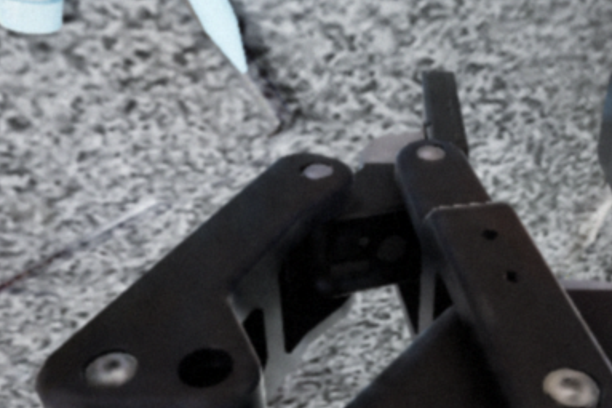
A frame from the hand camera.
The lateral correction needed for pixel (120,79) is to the left.
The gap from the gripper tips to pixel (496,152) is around 0.200 m.
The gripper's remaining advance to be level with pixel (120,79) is 0.133 m.
